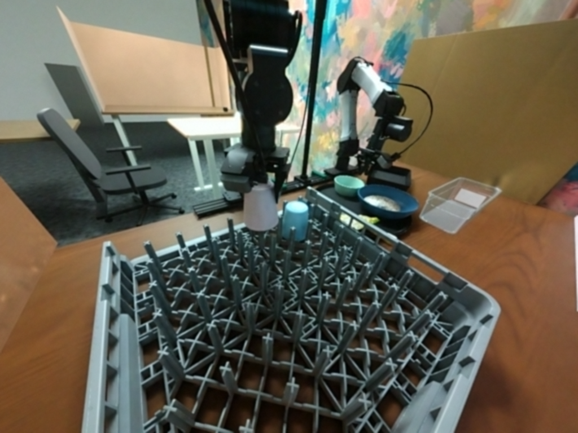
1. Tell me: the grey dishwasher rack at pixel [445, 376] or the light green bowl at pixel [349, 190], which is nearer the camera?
The grey dishwasher rack is nearer the lens.
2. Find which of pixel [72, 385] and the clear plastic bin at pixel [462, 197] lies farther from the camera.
The clear plastic bin at pixel [462, 197], by depth.
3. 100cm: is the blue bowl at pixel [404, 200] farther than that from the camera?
no
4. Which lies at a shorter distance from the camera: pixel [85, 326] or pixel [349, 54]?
Closer: pixel [85, 326]
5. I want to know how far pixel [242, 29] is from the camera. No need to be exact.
Maybe 21cm.
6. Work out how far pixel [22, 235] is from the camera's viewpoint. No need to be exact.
Roughly 36cm.
